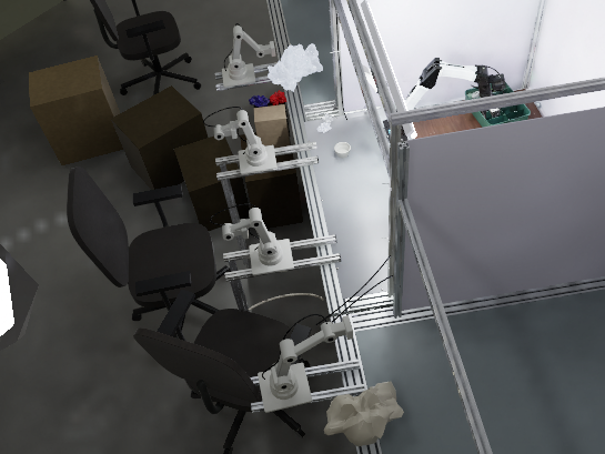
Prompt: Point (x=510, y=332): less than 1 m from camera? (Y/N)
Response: N

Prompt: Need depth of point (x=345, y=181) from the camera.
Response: 3.3 m

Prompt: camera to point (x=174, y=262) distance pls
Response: 3.4 m

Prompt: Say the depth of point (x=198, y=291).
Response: 3.3 m

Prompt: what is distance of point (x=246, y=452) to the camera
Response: 3.3 m

